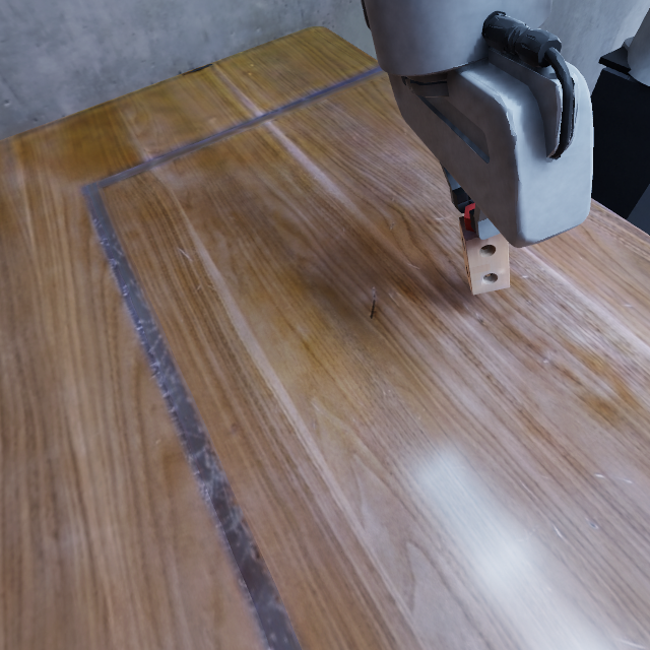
- Does the camera see the spot at (x=157, y=385) at a greater distance than the spot at (x=172, y=163)? (Y/N)
- N
- Where along the depth axis is the spot at (x=416, y=63), counting from the camera? Use a full sentence.
- From the lens, the spot at (x=416, y=63) is about 20.3 centimeters away.
- how far is it the spot at (x=157, y=385) to the spot at (x=599, y=191)
Use a full sentence.
- The estimated distance from the spot at (x=599, y=191) to the spot at (x=157, y=385) is 73.3 centimeters.
- Is the camera closer to the spot at (x=194, y=8) than to the spot at (x=361, y=618)? (Y/N)
- N
- Depth-wise, the spot at (x=364, y=452) or the spot at (x=599, y=191): which comes first? Use a full sentence.
- In the depth comparison of the spot at (x=364, y=452) and the spot at (x=599, y=191), the closer one is the spot at (x=364, y=452).
- I want to know how far the spot at (x=194, y=8) is from the spot at (x=416, y=63). Use a full sentence.
- The straight-line distance between the spot at (x=194, y=8) and the spot at (x=416, y=63) is 66.0 centimeters.
